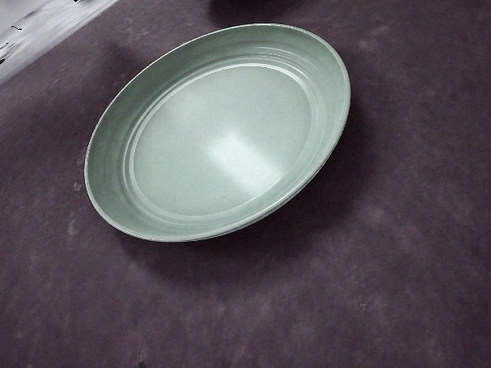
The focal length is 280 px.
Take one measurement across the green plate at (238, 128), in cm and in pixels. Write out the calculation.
Actual span ≈ 19.4 cm
Edges: (89, 198), (347, 69)
Span in pixels = sqrt((347 - 89)^2 + (198 - 69)^2) = 288 px
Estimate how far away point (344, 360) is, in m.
0.124
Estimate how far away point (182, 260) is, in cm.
17.5
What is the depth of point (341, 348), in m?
0.126
